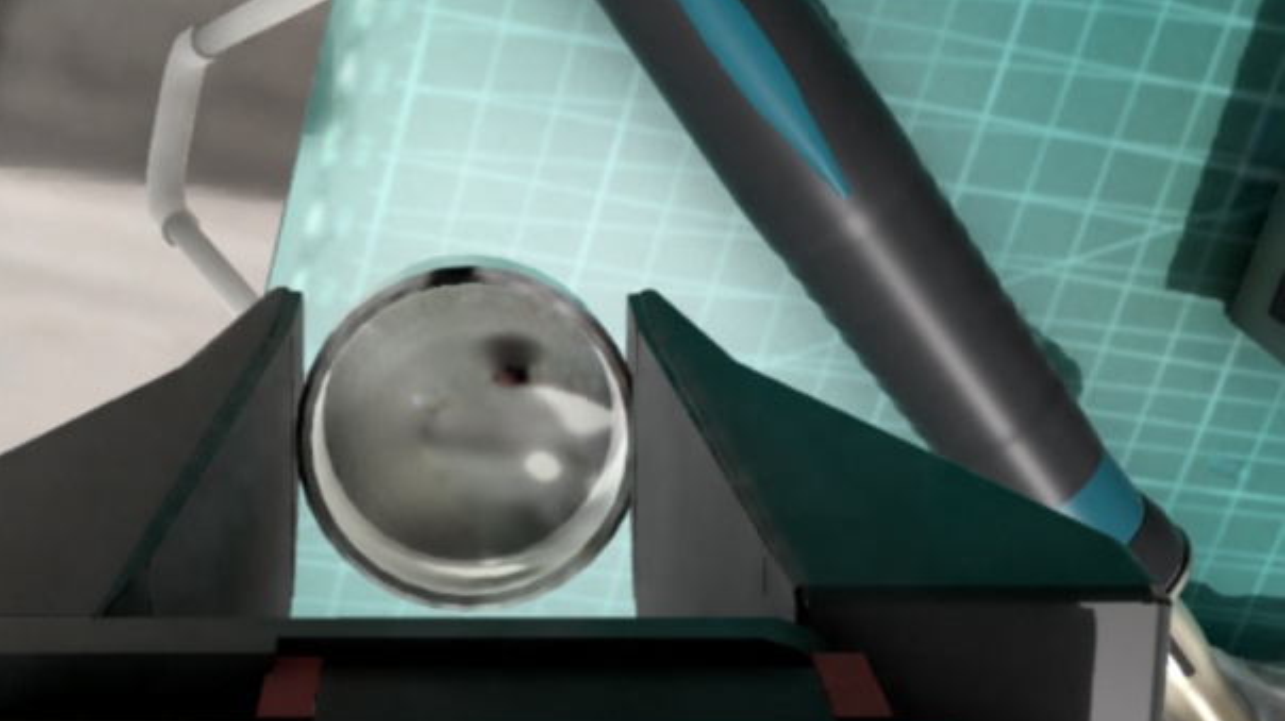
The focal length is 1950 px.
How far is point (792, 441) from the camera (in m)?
0.132
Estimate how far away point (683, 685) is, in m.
0.098
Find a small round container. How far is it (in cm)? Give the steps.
Position in the image: (475, 458)
Edge pixels: (464, 255), (464, 611)
Size in pixels = 611 − 255 = 356 px
Physical size ≈ 3.2 cm
Depth = focal length × physical size ÷ size in pixels = 1950 × 3.2 ÷ 356 = 17.5 cm
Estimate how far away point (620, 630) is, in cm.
10.2
